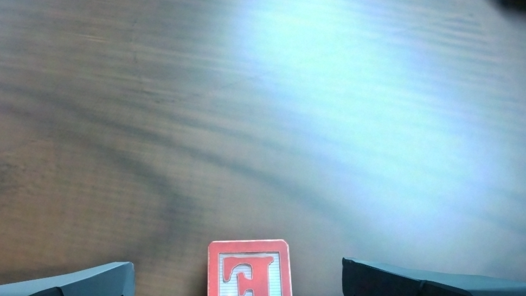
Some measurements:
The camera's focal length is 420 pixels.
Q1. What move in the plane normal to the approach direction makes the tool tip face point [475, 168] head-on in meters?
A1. right: 0.111 m, then up: 0.025 m

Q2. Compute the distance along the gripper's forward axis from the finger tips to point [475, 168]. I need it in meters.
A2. 0.052 m

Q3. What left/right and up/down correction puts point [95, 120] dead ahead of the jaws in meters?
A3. left: 0.072 m, then up: 0.045 m

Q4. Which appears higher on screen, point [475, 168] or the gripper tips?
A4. point [475, 168]

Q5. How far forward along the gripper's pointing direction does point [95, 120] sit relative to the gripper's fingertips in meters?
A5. 0.071 m

